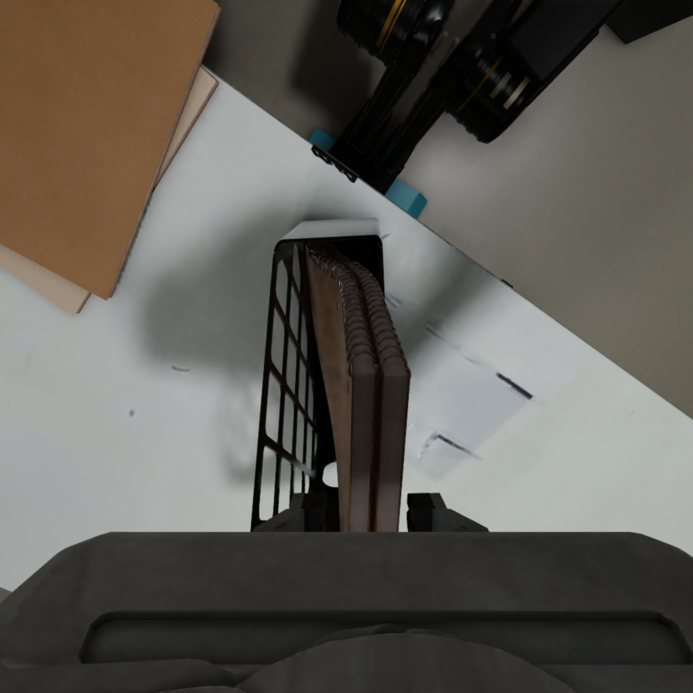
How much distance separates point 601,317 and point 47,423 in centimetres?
126.8

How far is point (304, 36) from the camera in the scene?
0.939 meters

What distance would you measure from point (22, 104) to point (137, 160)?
0.095m

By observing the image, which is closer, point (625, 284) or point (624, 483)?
point (624, 483)

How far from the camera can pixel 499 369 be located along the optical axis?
434mm

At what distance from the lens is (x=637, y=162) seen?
100.7 centimetres

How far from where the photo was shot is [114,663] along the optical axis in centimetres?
8.1

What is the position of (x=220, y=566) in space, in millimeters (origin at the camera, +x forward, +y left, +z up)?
(124, 37, -65)

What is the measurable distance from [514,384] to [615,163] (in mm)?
880

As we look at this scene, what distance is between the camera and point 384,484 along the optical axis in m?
0.164

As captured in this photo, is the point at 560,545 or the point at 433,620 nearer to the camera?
the point at 433,620

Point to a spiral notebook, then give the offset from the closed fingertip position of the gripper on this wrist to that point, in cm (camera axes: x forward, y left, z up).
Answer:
(358, 388), offset (-4.8, 0.5, 6.0)

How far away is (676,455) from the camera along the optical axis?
466 millimetres

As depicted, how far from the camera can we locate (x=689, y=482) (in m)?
0.480

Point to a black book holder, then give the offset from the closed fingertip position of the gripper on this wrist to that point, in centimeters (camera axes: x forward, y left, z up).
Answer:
(356, 243), offset (18.9, 0.0, 16.9)

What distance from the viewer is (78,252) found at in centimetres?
38.5

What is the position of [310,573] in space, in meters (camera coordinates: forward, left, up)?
(0.122, 0.010, -0.066)

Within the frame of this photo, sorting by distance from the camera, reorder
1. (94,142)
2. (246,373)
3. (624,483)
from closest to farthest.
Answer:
(94,142) → (246,373) → (624,483)

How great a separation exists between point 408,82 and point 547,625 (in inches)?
23.76
